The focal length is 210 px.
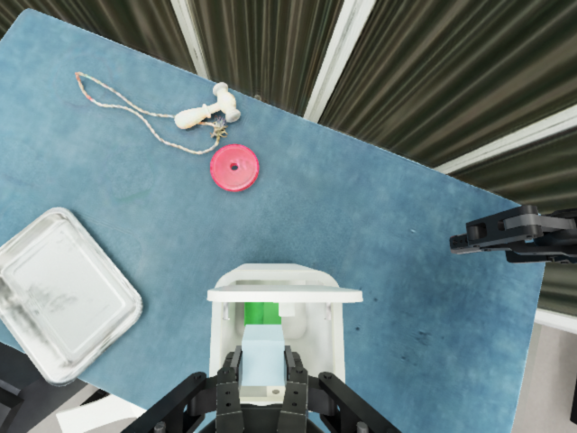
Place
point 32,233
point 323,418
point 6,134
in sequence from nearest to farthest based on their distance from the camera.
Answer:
point 323,418, point 32,233, point 6,134

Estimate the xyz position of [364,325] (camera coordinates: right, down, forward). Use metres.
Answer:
(0.133, 0.200, 0.407)

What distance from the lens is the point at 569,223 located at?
19.3cm

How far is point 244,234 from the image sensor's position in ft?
1.309

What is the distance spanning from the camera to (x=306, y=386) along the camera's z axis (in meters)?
0.125

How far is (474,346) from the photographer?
0.430 metres

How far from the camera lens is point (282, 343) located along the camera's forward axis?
17.8 centimetres

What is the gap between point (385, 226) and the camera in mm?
441

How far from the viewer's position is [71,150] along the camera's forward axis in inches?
14.72

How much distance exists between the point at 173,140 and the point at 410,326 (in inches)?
22.86

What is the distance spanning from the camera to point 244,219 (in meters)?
0.403

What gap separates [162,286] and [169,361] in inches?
5.06

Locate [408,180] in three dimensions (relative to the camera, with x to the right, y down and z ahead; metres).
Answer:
(0.237, -0.072, 0.463)

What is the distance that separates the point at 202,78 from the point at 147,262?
394 mm

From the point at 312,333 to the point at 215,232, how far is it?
24.3cm

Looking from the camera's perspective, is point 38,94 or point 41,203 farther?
point 38,94

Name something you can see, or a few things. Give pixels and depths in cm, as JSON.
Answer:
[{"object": "cord", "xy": [217, 131], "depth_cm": 41.2}, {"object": "silver metal tray", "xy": [67, 307], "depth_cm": 33.3}, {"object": "cream toy hammer", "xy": [187, 120], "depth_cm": 38.8}, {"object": "pale blue-grey cube", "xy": [265, 369], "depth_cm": 17.4}, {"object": "red disc", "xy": [251, 166], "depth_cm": 40.7}]

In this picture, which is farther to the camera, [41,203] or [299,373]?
[41,203]
